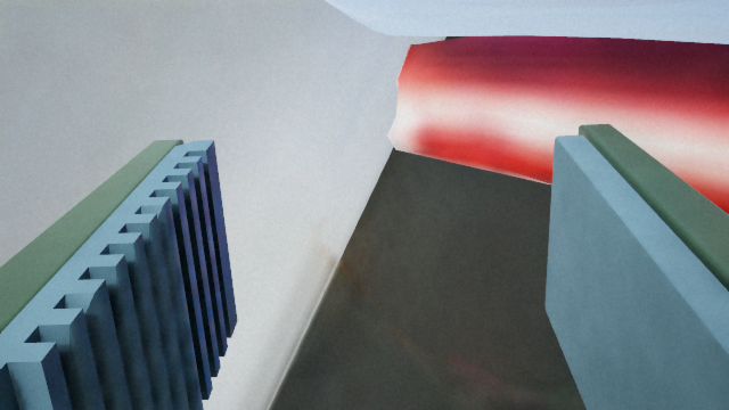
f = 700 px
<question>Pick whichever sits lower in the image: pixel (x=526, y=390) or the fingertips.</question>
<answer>pixel (x=526, y=390)</answer>
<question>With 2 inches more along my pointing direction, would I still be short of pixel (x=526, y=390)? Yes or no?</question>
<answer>yes</answer>
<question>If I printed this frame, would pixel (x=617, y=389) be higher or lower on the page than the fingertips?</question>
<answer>lower</answer>
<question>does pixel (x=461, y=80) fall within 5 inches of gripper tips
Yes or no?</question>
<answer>yes</answer>
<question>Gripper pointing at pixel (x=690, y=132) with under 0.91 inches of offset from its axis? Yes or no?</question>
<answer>no</answer>
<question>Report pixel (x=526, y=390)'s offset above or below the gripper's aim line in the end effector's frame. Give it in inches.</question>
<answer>down by 3.2</answer>
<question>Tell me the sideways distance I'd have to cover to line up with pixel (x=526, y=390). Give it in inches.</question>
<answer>right by 1.5</answer>
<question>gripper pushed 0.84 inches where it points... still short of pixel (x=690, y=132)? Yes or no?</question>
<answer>no</answer>
